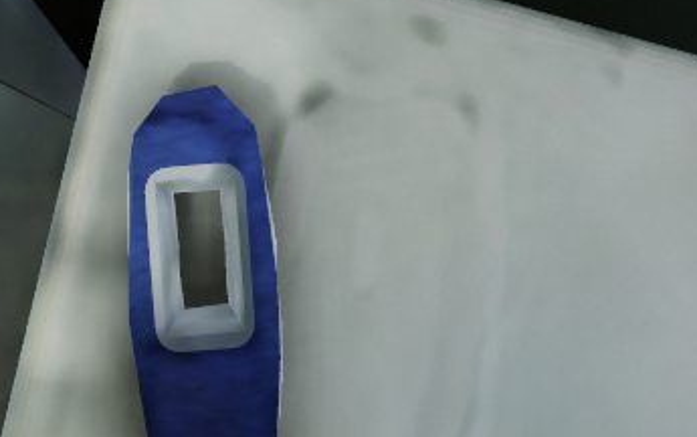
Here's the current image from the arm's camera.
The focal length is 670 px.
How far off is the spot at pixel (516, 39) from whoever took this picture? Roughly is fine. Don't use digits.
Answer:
Fourteen centimetres
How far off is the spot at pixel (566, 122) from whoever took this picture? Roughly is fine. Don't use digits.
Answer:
Fourteen centimetres
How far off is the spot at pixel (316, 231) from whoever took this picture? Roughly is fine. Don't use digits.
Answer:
Thirteen centimetres
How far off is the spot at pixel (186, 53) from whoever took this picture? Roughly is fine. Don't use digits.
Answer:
Twelve centimetres
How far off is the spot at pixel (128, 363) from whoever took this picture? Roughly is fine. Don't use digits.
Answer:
Twelve centimetres
